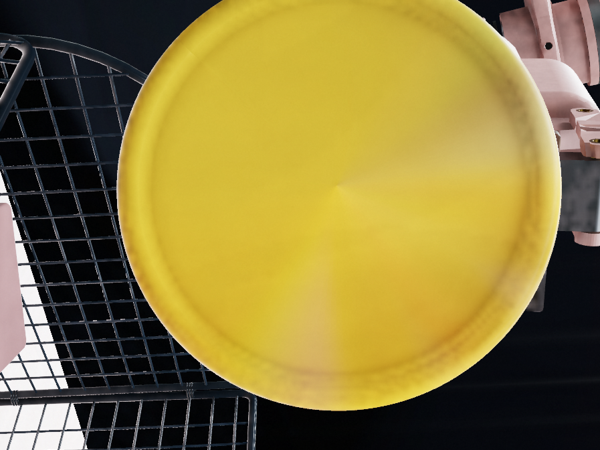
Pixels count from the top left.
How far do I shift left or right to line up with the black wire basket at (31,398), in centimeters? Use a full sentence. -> Centering the tool tip on the black wire basket at (31,398) calls for a sideways translation of 17.1 centimeters to the left.
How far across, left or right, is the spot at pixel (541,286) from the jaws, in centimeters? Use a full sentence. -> Centering the tool tip on the spot at pixel (541,286) calls for a sideways translation of 4.4 centimeters to the right.
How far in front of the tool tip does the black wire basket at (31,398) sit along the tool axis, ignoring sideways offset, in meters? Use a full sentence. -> Counting only the direction the gripper points, the black wire basket at (31,398) is ahead of the jaw tips by 0.261 meters.
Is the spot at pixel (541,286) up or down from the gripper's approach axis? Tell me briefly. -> It's down in the gripper's frame.
